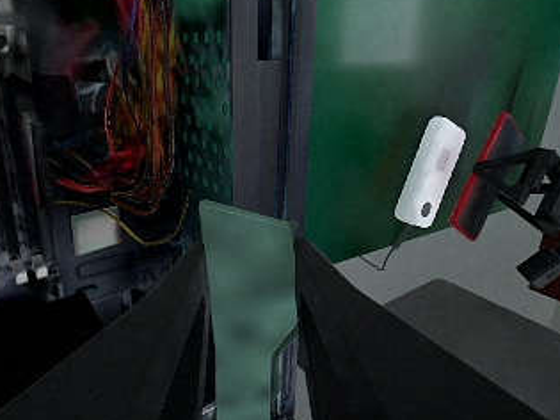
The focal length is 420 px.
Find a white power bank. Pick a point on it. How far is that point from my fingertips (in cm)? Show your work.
Where the fingertips would meet: at (250, 257), depth ≈ 11.7 cm
White power bank: at (440, 130), depth ≈ 56.0 cm
Forward = object depth − fingertip depth = 56.0 − 11.7 = 44.3 cm
Right of the fingertips ≈ 25.7 cm
Down from the fingertips ≈ -9.4 cm
Total distance = √(forward² + right² + down²) = √(44.3² + 25.7² + (-9.4)²) = 52.1 cm
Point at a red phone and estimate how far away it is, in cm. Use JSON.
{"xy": [473, 218], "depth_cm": 56.2}
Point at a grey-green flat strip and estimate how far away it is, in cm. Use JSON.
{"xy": [248, 298], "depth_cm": 12.0}
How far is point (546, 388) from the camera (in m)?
0.421
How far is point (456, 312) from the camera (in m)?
0.542
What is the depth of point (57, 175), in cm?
30.2
